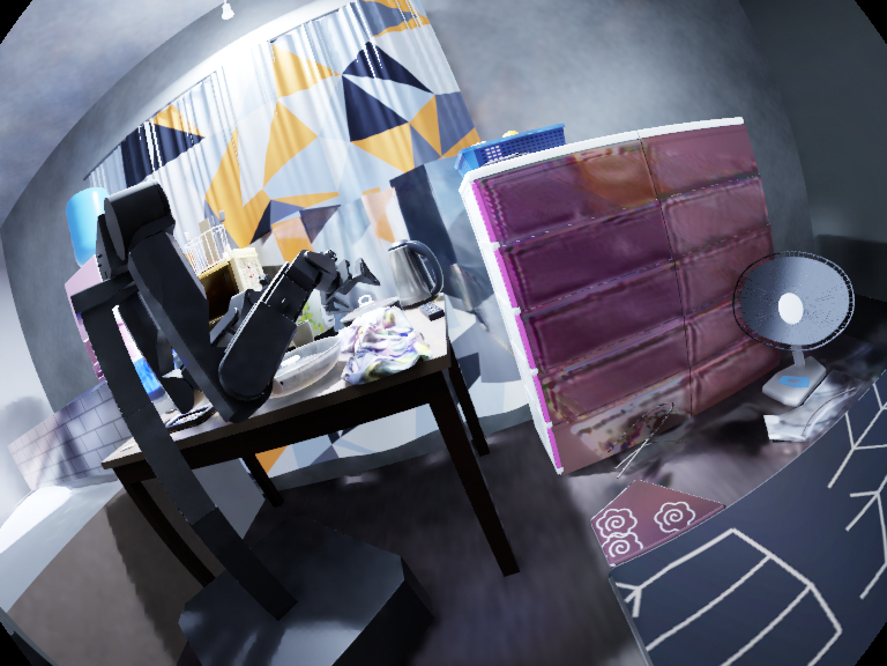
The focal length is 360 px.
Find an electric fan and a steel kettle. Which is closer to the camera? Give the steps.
Electric fan: pixel (803, 306), depth: about 86.4 cm
Steel kettle: pixel (419, 285), depth: about 125.9 cm
Depths: 86.4 < 125.9
Closer to the camera: electric fan
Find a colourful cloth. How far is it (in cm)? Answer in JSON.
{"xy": [395, 345], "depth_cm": 76.7}
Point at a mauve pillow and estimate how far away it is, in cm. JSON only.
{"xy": [645, 520], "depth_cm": 84.5}
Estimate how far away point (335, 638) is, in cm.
58.7
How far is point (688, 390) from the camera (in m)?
1.169
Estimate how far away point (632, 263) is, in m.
1.057
